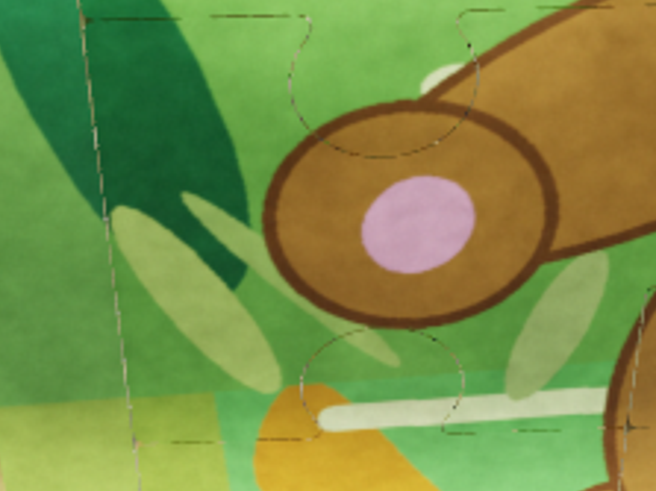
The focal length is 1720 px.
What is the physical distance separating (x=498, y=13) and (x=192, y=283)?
0.107ft

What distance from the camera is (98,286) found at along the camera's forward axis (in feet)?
0.434

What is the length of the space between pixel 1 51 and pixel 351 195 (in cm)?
2.7

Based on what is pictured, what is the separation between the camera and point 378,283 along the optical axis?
5.23 inches

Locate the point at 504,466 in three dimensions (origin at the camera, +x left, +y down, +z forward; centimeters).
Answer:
(-1.5, 1.9, 14.7)

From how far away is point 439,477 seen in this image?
0.147 meters

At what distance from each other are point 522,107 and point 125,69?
0.092 ft

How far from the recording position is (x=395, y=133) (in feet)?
0.405

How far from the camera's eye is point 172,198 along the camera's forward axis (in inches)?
4.99

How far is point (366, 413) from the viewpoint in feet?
0.466

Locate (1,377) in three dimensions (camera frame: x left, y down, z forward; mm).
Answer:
(26, 11, 138)

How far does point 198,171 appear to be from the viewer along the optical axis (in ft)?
0.411

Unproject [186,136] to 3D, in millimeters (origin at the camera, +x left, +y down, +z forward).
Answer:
(10, -8, 123)

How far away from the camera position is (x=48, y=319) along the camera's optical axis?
0.134 m

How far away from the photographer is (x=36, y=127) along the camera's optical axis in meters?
0.122
